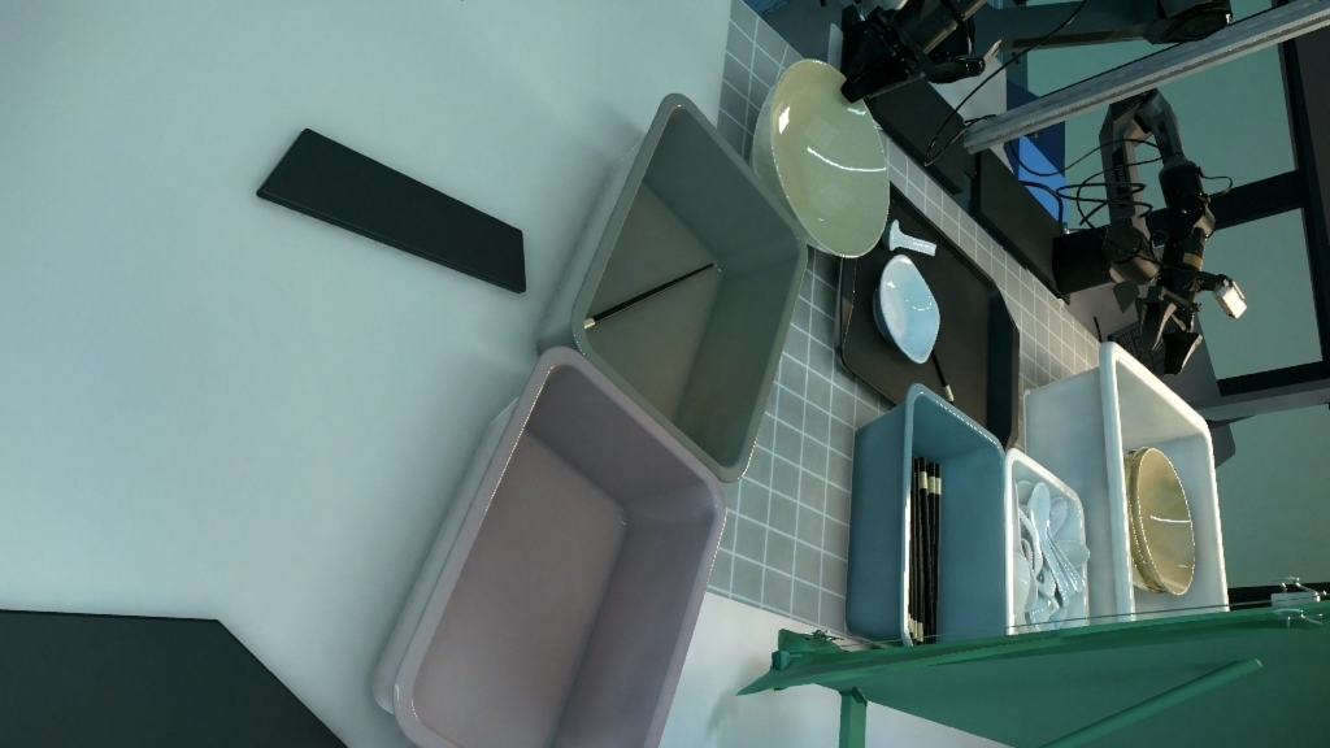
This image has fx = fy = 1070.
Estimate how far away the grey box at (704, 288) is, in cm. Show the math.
Actual span ≈ 22.0 cm
Edge pixels: (583, 234), (789, 327)
Apparent span = sqrt((789 - 583)^2 + (327 - 234)^2) = 226 px
Distance = focal length * actual span / apparent span = 1070 * 22.0 / 226 = 104.2 cm
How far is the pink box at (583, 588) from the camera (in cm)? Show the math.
Actual span ≈ 21.5 cm
Edge pixels: (443, 523), (691, 638)
Apparent span = sqrt((691 - 443)^2 + (638 - 523)^2) = 273 px
Distance = focal length * actual span / apparent span = 1070 * 21.5 / 273 = 84.3 cm
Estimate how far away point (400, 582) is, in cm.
76.9
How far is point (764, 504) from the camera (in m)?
1.094
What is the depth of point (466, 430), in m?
0.839
